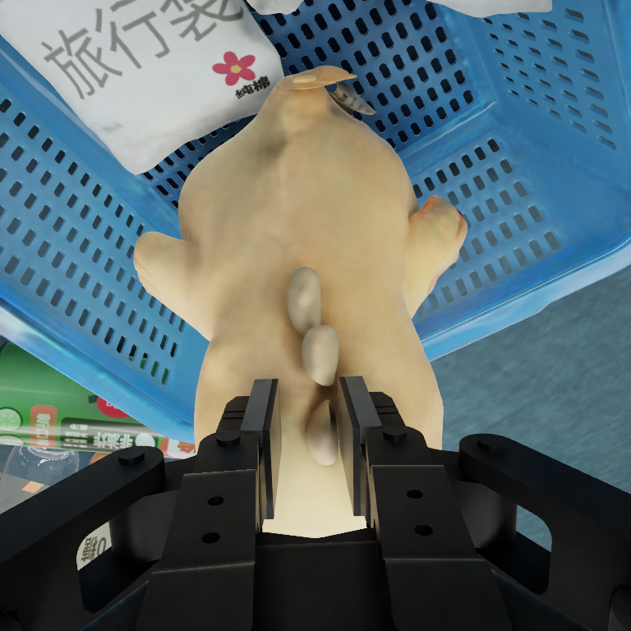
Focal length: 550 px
Q: From the camera's point of view, is the blue basket at (549, 163) more than 0.3 metres away? Reply YES or NO.
A: NO
Q: Relative to the camera, is the point at (530, 342) farther off than the point at (452, 272)? Reply YES or NO.
A: YES
Q: Using depth, how far is the blue basket at (549, 163) from the point at (406, 421)? Round it. Reply in plain English.
A: The distance of the blue basket at (549, 163) from the point at (406, 421) is about 0.16 metres.
Q: Is the point at (406, 421) less than 0.4 metres away from where the picture was taken? Reply YES or NO.
A: YES
Q: Could you tell me how far apart the point at (530, 342) and the point at (129, 471) really are? Round it. Reply in plain English.
A: Measured in 3D, the distance from the point at (530, 342) to the point at (129, 471) is 0.38 metres.
Q: What is the true 3D distance from the point at (186, 235) to the point at (98, 531)? Round it. Reply in plain English.
A: Straight-line distance, the point at (186, 235) to the point at (98, 531): 0.27 metres.
Q: If I'm looking through this camera, how far away is the point at (186, 235)? Round it. Reply in plain English.
A: The estimated depth of the point at (186, 235) from the camera is 0.25 metres.
Q: Depth-wise, the point at (548, 162) or the point at (98, 531): which comes first? Reply in plain English.
A: For the point at (548, 162) versus the point at (98, 531), closer to the camera is the point at (548, 162).
